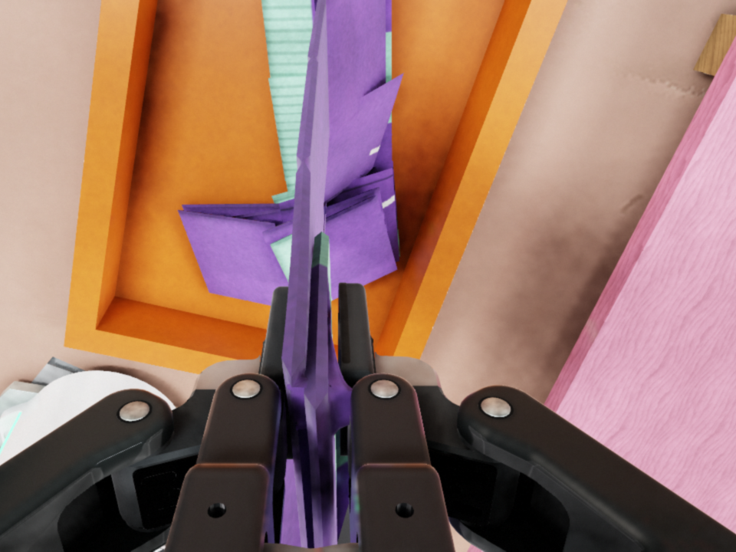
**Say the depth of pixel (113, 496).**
4.4 inches

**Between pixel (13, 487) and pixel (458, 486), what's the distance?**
2.8 inches

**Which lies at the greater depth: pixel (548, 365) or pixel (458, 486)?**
pixel (548, 365)

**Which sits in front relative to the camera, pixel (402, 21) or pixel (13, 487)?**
pixel (13, 487)

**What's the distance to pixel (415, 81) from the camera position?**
18.1 inches

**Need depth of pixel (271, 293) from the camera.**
18.7 inches

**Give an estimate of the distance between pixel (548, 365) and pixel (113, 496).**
20.7 inches

